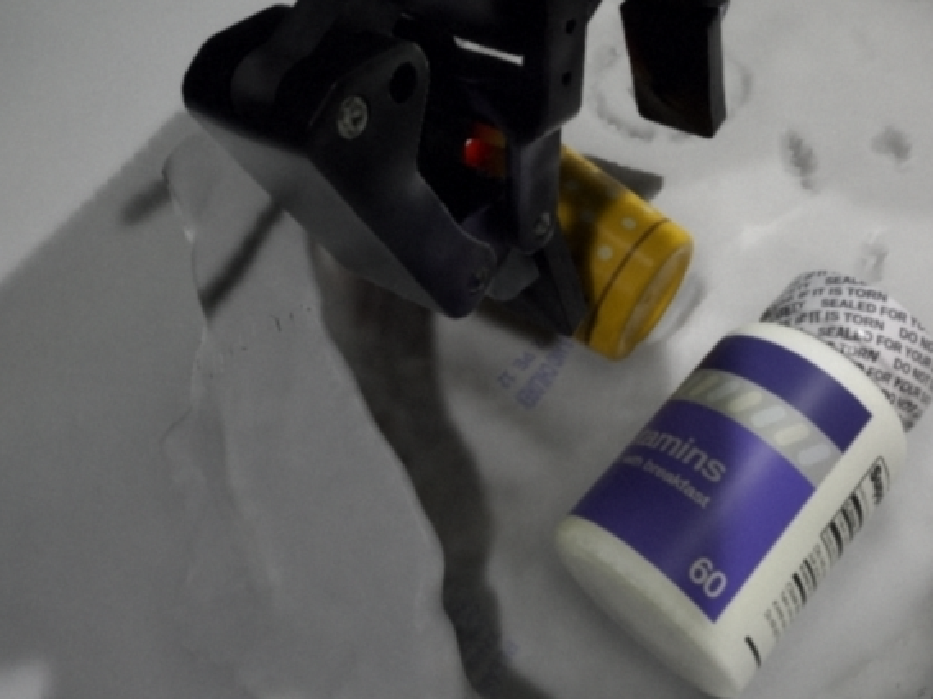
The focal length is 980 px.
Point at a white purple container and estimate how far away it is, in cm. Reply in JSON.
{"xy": [779, 514], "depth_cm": 18.5}
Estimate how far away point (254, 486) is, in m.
0.188
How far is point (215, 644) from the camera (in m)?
0.193
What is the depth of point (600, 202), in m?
0.239
